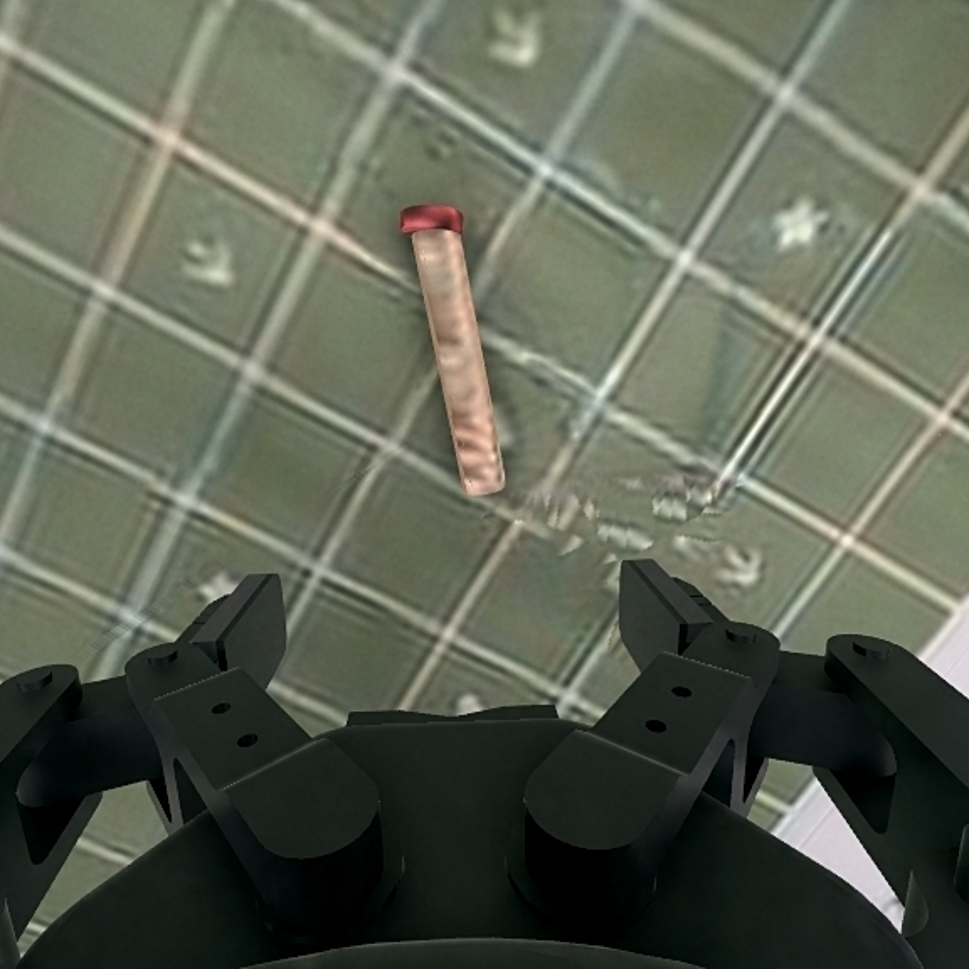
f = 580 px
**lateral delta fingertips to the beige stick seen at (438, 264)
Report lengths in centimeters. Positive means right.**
-0.3

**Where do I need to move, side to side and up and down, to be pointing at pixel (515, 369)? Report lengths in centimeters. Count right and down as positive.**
[2.1, -5.6]

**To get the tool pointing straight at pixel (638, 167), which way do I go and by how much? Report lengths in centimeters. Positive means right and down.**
[5.5, -11.4]

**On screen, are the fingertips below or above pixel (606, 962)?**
above

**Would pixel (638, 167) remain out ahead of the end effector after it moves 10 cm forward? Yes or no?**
no

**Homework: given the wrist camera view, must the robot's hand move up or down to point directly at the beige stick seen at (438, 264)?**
up

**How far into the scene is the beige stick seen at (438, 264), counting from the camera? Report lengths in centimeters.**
16.1

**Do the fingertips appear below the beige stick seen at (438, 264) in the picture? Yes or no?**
yes

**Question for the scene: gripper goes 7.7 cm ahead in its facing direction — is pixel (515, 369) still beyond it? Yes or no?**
no

